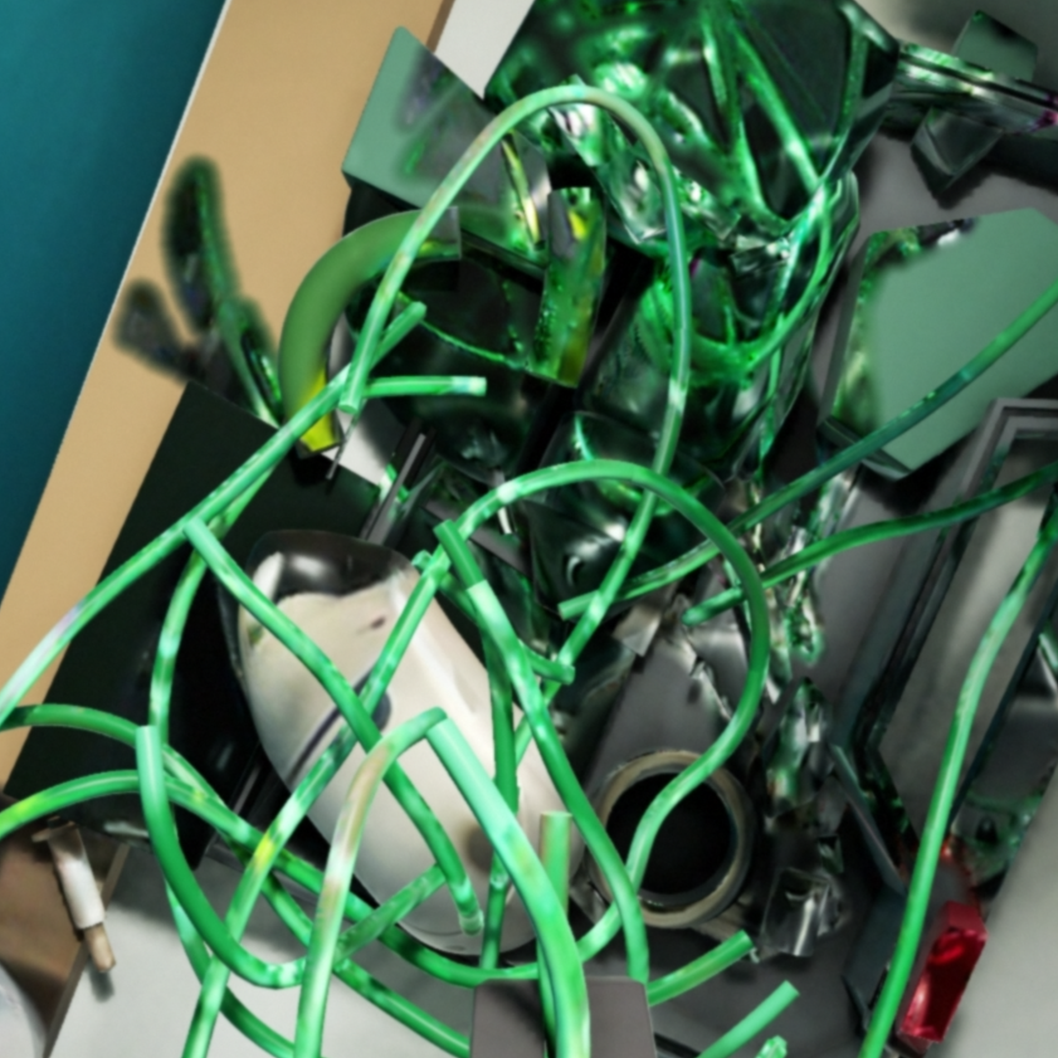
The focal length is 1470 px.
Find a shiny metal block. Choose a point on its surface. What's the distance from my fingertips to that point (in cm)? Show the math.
Where the fingertips would meet: at (555, 999), depth ≈ 18.1 cm
Shiny metal block: at (796, 888), depth ≈ 42.5 cm
Ahead = object depth − fingertip depth = 42.5 − 18.1 = 24.4 cm
Right of the fingertips ≈ 8.1 cm
Down from the fingertips ≈ 3.6 cm
Distance = √(ahead² + right² + down²) = √(24.4² + 8.1² + 3.6²) = 26.0 cm
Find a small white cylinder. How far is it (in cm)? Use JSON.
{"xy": [74, 883], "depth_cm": 43.3}
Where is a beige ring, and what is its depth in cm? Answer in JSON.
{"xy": [745, 824], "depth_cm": 41.1}
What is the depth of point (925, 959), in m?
0.385
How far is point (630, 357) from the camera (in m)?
0.401
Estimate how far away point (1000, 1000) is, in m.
0.440
